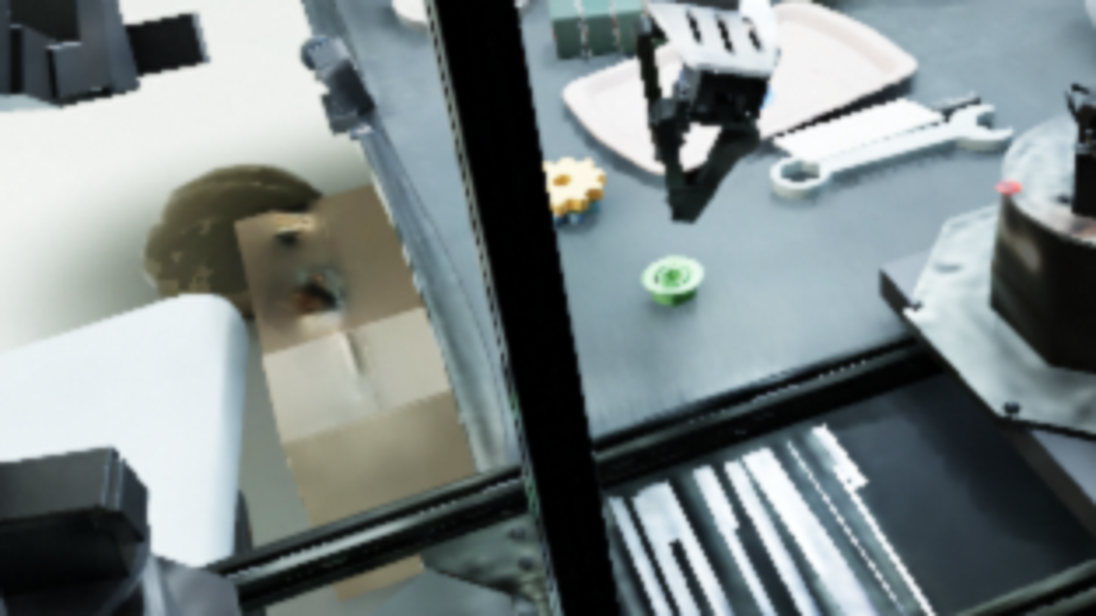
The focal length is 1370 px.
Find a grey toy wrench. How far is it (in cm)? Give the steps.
Location: (901, 148)
Endpoints: (770, 182), (983, 128)
Apparent size = √((983 − 770)² + (182 − 128)²) = 220 px
True size ≈ 14.5 cm
Depth = focal length × true size ÷ apparent size = 1370 × 14.5 ÷ 220 = 90.3 cm
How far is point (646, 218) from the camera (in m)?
0.851
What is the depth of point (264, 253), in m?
1.777
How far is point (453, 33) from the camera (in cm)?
32.7
